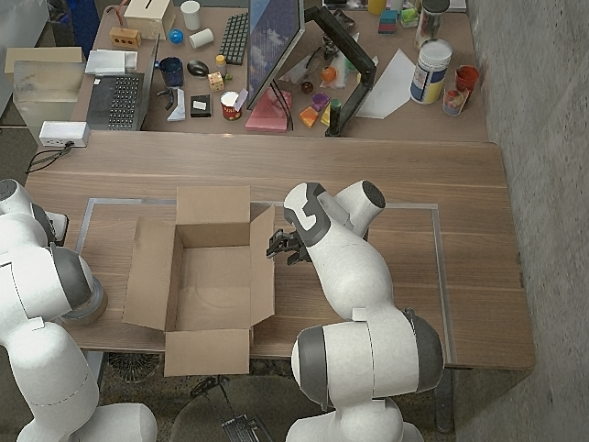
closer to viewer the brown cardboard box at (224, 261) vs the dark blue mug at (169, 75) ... the brown cardboard box
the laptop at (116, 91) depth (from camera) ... 2.21 m
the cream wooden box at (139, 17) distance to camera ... 2.29 m
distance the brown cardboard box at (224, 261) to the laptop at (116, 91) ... 0.89 m
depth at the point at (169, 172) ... 1.89 m
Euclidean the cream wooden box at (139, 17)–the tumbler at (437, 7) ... 1.09 m
